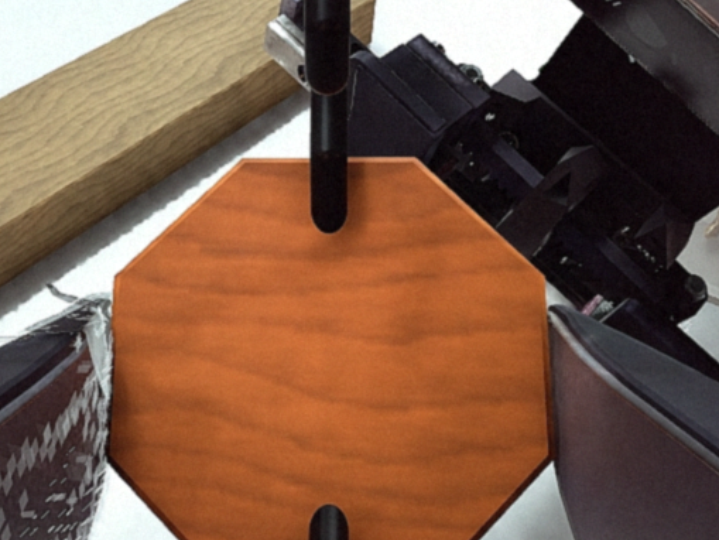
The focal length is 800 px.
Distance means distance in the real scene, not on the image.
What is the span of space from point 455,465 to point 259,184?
0.134 ft

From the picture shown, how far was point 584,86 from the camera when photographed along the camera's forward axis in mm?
182

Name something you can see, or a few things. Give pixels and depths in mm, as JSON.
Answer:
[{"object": "hooked cap", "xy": [284, 376], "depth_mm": 93}]

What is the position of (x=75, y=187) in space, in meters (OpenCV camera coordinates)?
(-0.121, -0.035, 0.339)

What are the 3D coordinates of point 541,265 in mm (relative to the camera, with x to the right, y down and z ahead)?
(45, -1, 199)

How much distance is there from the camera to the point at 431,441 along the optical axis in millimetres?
91

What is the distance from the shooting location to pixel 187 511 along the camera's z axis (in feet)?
0.291

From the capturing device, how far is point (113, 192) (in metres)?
0.360

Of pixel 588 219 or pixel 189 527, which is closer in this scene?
pixel 189 527

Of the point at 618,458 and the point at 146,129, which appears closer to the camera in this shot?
the point at 618,458

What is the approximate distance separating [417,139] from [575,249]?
4.9 centimetres

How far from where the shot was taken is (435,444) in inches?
3.60

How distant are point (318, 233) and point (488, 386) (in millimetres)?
27

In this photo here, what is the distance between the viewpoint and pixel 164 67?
1.291 ft

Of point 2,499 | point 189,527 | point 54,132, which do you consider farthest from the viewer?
point 54,132

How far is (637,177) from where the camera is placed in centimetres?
18.3

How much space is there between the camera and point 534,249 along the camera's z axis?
0.188m
